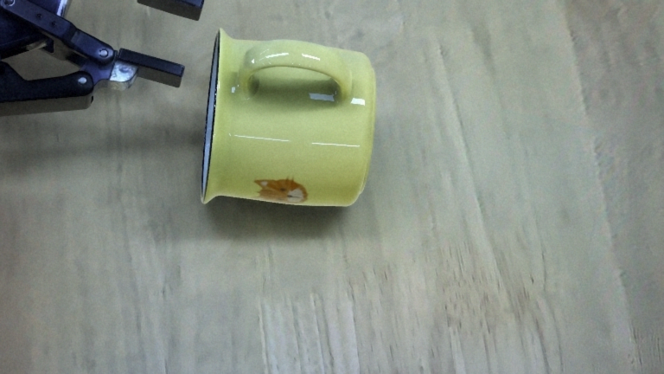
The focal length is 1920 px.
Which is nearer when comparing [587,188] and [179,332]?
[179,332]

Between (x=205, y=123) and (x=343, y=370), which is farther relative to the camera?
(x=205, y=123)

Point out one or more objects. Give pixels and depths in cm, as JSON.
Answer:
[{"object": "yellow mug", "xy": [293, 93], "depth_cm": 101.0}]

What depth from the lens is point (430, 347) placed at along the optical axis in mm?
1027

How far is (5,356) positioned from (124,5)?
251 millimetres

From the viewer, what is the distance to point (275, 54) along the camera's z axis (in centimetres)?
97.9

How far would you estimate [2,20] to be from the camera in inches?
40.52

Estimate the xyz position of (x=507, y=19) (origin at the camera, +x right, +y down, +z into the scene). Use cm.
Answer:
(10.7, -10.2, 116.8)

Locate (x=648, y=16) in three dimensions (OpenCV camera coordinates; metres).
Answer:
(0.194, -0.104, 1.178)

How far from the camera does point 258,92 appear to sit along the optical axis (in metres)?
1.008

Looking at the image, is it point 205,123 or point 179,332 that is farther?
point 205,123

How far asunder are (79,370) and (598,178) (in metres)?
0.318

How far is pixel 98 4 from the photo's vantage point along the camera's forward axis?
45.37 inches

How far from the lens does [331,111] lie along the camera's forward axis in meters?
1.011

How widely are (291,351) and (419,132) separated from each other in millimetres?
167

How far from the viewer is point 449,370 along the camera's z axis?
101.9cm

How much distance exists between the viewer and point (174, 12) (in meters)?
1.063

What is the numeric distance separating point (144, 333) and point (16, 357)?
0.224 feet
